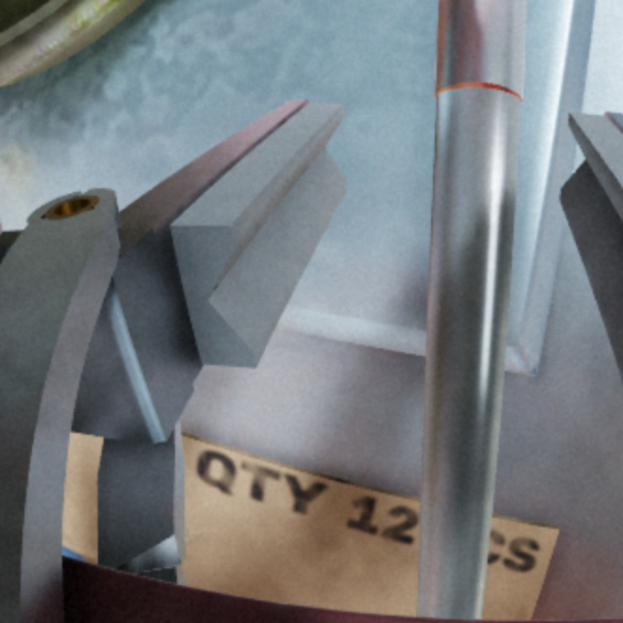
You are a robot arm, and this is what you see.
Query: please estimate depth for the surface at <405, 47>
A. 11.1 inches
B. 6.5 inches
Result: B
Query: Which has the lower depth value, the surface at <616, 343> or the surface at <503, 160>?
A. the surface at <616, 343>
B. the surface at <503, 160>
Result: A
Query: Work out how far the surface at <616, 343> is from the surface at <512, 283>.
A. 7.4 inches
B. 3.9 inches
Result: B
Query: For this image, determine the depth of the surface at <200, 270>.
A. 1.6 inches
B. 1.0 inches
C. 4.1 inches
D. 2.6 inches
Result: D
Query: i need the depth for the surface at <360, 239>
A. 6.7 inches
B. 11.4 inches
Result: A
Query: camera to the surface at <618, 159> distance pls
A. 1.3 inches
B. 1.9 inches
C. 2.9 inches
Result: C
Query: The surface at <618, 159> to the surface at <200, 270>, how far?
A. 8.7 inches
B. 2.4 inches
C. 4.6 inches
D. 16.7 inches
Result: B
